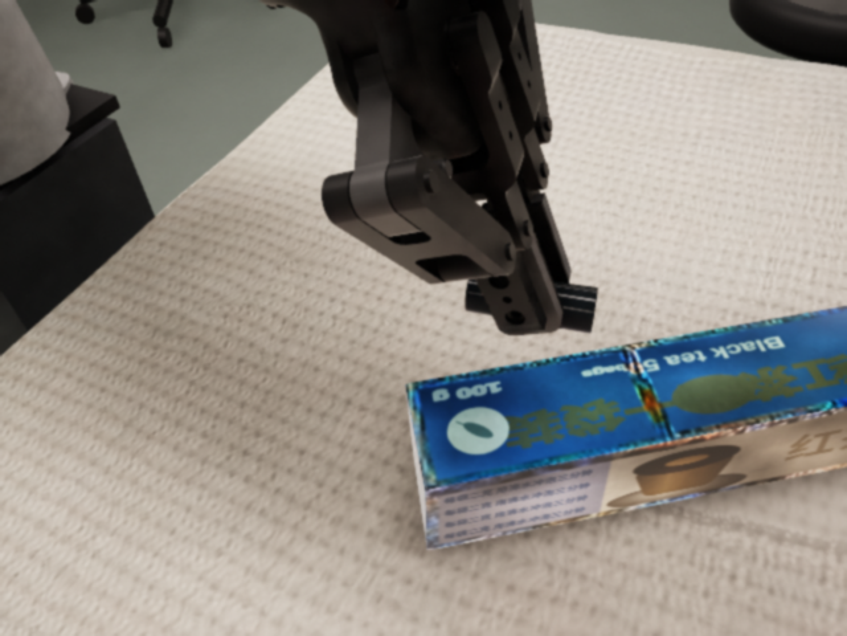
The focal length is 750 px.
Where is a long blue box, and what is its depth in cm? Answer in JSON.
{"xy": [597, 441], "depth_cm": 27.7}
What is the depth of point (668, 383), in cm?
29.4
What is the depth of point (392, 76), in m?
0.165
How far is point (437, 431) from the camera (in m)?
0.284
